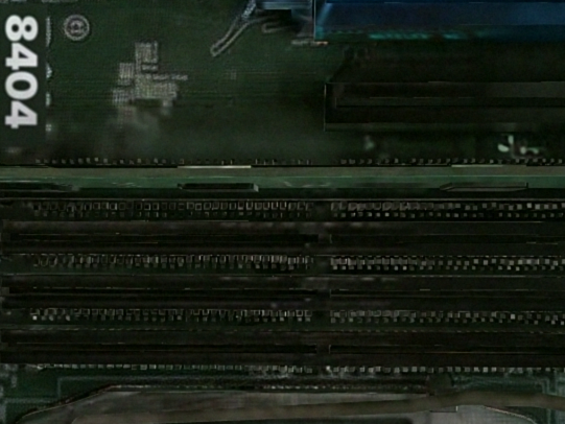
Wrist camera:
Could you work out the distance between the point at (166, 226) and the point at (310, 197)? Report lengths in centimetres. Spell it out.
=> Three centimetres.
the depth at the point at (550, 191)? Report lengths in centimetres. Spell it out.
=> Twelve centimetres.
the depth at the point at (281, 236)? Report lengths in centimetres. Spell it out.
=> Thirteen centimetres.
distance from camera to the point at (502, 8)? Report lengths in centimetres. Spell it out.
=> Twelve centimetres.
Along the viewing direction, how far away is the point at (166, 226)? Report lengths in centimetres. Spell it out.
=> Twelve centimetres.
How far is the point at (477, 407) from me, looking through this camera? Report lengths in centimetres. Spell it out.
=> Twelve centimetres.
